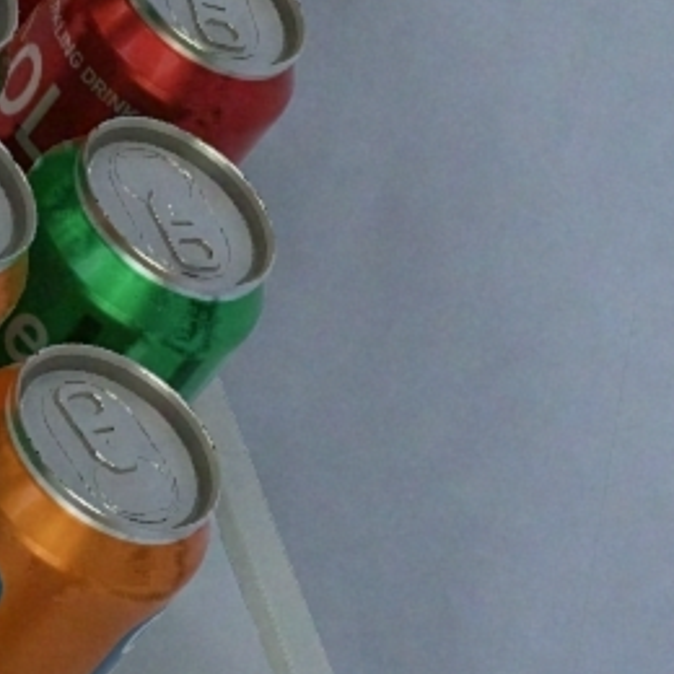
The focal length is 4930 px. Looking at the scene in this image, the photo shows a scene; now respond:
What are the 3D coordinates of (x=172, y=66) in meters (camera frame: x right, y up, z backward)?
(-0.041, 0.067, -1.223)

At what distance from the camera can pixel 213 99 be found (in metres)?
1.228

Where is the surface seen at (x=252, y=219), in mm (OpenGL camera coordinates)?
(-20, 28, -1192)

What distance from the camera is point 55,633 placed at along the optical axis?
109.8 cm

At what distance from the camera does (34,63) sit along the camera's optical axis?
1.243m

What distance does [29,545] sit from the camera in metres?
1.084

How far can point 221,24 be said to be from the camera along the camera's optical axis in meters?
1.240

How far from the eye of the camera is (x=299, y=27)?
49.34 inches

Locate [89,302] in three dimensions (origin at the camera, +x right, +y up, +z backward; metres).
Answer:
(-0.058, 0.008, -1.156)

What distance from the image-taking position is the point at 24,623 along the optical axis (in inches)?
43.15

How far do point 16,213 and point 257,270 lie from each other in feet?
0.220

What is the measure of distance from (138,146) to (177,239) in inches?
1.21

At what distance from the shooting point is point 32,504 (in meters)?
1.084

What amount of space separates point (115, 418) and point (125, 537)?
3.5 cm

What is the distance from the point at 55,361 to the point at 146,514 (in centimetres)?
4.3

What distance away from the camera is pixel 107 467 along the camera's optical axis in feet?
3.608
